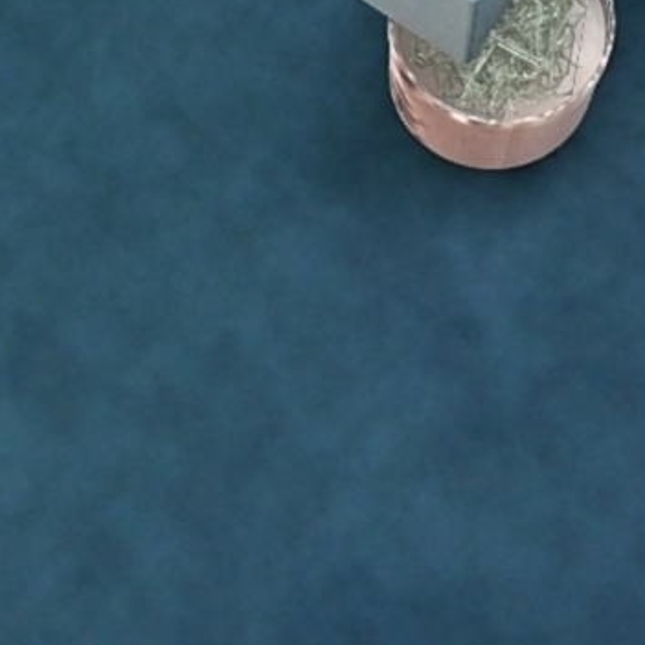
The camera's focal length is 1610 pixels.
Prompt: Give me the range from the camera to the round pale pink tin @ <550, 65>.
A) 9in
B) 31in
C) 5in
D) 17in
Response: D

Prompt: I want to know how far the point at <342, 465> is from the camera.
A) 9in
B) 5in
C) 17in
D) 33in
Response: C

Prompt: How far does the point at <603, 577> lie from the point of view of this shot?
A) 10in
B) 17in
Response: B

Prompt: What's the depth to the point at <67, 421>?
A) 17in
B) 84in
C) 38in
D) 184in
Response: A

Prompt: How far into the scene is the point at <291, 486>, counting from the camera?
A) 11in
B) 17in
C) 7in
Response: B

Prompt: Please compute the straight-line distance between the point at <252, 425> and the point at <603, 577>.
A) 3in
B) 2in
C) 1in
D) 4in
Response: D

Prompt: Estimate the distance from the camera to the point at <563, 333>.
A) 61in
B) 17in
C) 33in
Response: B

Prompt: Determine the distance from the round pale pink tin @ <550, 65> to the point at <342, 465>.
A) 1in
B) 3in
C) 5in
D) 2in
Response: C

